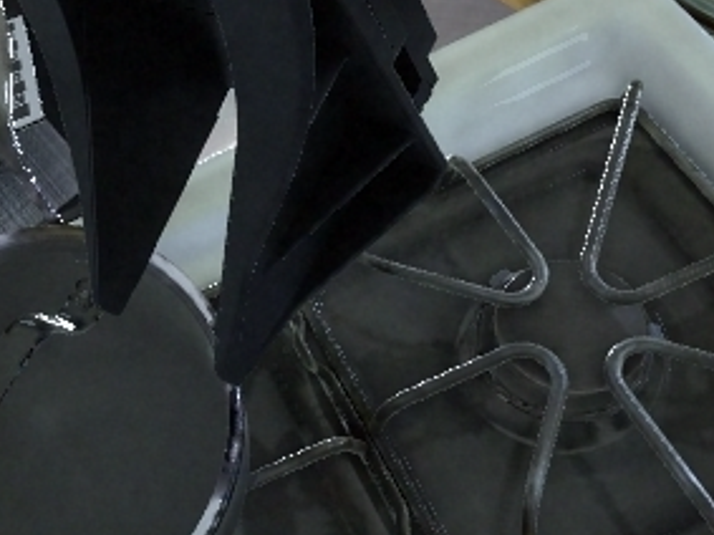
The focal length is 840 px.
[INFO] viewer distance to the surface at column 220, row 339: 21.2 centimeters
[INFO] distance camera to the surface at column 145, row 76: 22.3 centimeters
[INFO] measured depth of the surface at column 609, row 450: 45.2 centimeters
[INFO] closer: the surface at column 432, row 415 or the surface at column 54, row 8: The surface at column 54, row 8
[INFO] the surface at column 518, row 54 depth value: 51.3 centimeters
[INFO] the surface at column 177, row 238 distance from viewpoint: 47.1 centimeters
